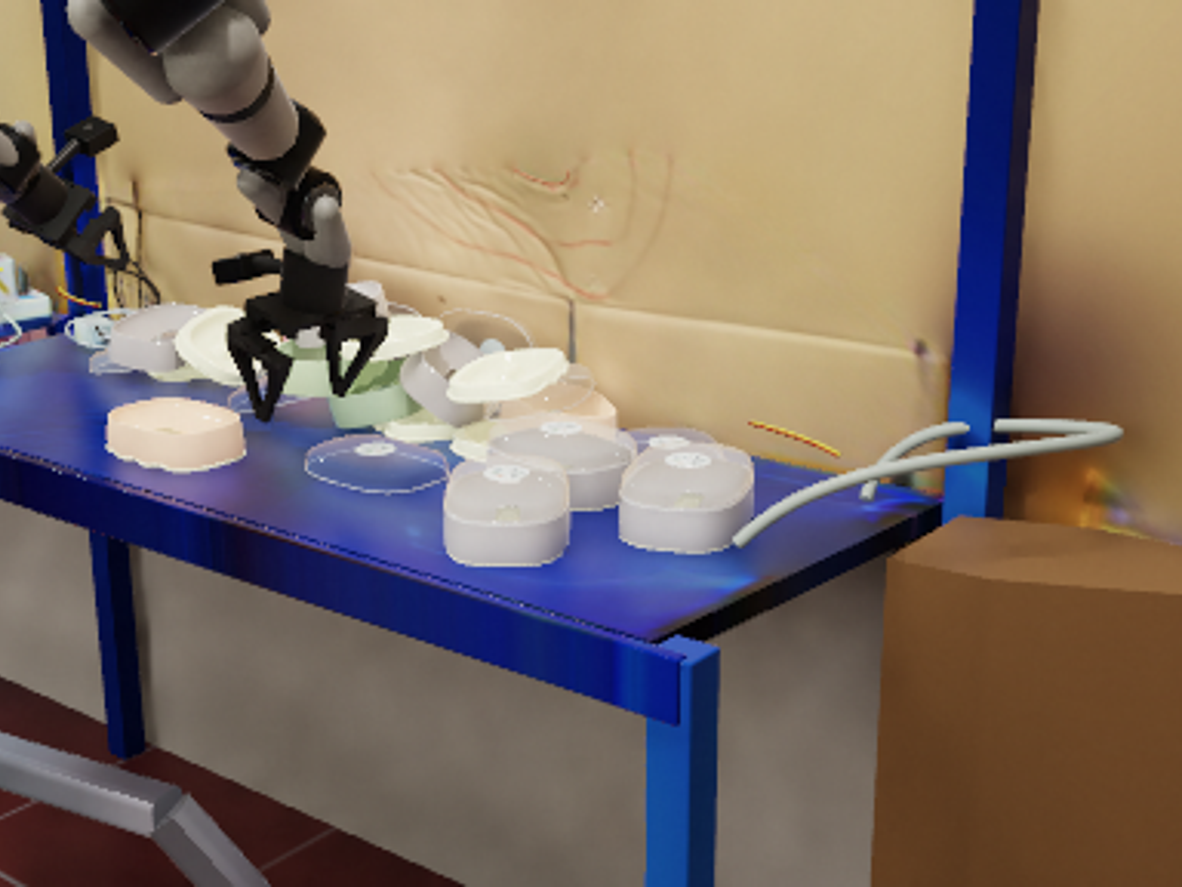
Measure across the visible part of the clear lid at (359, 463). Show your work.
Real span ≈ 12.7 cm
Opposite edges: (304, 463), (445, 463)
Apparent span = 445 − 304 = 141 px
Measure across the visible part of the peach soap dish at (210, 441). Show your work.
Real span ≈ 12.8 cm
Opposite edges: (107, 432), (242, 432)
Apparent span = 242 − 107 = 135 px
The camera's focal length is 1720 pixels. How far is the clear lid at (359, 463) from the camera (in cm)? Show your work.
Depth = focal length × real span ÷ apparent span = 1720 × 12.7 ÷ 141 = 154.9 cm
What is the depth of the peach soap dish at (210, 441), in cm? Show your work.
Depth = focal length × real span ÷ apparent span = 1720 × 12.8 ÷ 135 = 163.1 cm
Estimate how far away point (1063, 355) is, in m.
1.327
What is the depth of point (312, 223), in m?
1.389
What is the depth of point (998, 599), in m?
1.245
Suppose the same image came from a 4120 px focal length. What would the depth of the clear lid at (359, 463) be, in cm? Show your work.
Depth = focal length × real span ÷ apparent span = 4120 × 12.7 ÷ 141 = 371.1 cm
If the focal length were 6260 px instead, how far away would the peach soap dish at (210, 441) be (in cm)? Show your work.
Depth = focal length × real span ÷ apparent span = 6260 × 12.8 ÷ 135 = 593.5 cm
